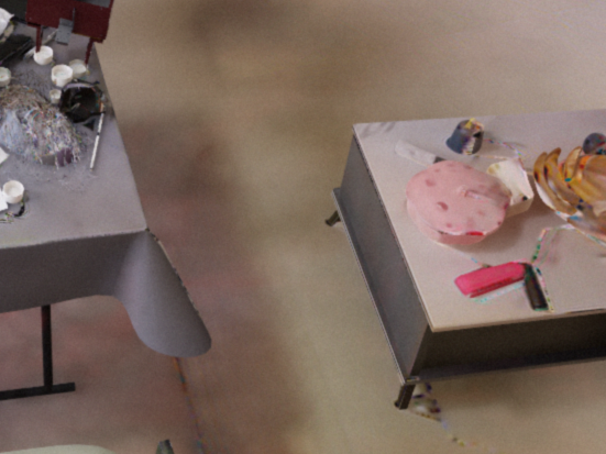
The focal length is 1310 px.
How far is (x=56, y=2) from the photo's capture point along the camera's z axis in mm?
2452

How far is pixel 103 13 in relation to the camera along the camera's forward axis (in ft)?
8.085

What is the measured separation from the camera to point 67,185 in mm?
2459

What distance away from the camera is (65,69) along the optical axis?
262.8 cm

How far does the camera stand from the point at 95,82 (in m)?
2.508

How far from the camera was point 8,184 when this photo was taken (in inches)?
94.96
